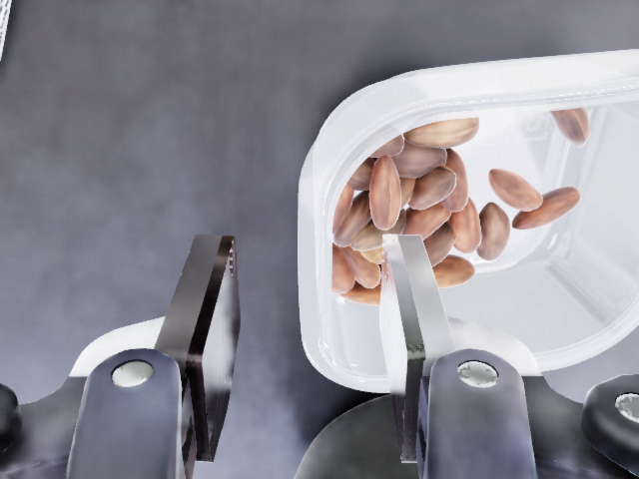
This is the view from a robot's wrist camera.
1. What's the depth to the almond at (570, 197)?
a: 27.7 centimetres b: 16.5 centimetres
b
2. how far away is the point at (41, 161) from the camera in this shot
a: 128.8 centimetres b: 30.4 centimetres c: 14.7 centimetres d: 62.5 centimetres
c
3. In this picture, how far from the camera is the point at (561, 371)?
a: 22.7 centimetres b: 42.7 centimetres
a
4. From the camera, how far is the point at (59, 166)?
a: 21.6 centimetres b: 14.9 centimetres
b
